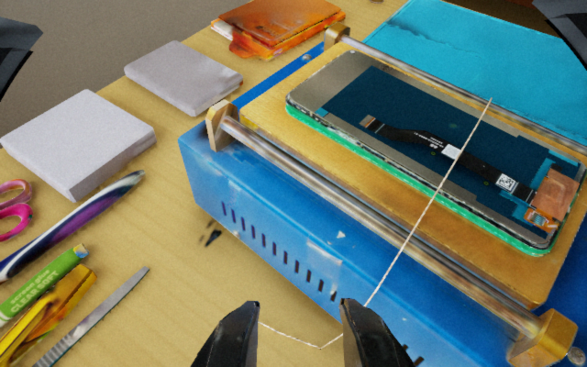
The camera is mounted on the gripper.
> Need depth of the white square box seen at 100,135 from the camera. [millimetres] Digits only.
351
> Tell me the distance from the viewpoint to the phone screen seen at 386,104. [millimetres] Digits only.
242
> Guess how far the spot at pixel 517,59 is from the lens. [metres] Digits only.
0.487
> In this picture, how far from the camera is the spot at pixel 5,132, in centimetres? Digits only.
128.1
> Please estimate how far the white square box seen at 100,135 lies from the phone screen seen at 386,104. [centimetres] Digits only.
25.5
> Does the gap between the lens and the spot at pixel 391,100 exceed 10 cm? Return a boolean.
True
